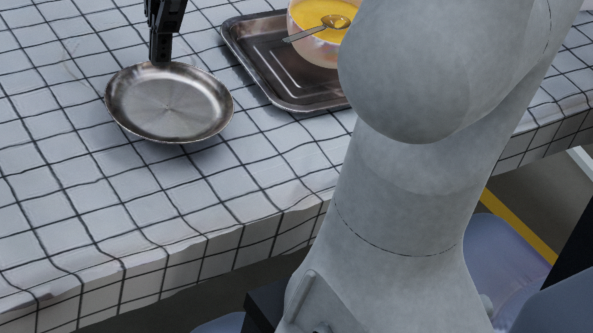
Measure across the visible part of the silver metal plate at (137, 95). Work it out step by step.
Actual span ≈ 13.9 cm
Opposite edges: (104, 102), (233, 102)
Span in pixels = 233 − 104 = 129 px
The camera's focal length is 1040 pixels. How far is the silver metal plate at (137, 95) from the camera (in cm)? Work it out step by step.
Depth = focal length × actual span / span in pixels = 1040 × 13.9 / 129 = 112.1 cm
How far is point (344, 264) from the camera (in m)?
0.849
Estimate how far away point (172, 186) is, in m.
1.061
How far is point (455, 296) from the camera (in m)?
0.845
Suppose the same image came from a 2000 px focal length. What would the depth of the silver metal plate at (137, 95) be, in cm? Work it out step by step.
Depth = focal length × actual span / span in pixels = 2000 × 13.9 / 129 = 215.5 cm
